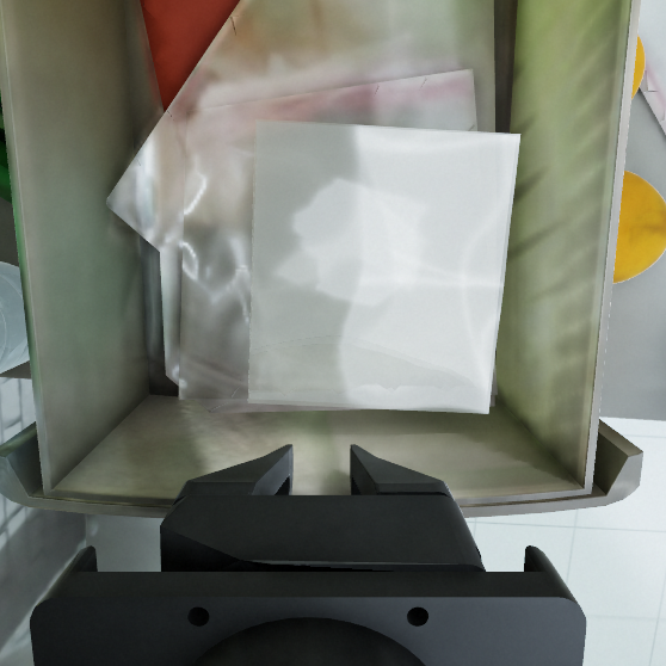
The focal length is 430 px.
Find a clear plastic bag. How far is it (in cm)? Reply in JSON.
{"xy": [362, 260], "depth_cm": 19.7}
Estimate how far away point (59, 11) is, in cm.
17.3
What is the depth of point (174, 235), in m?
0.21
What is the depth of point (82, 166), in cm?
18.9
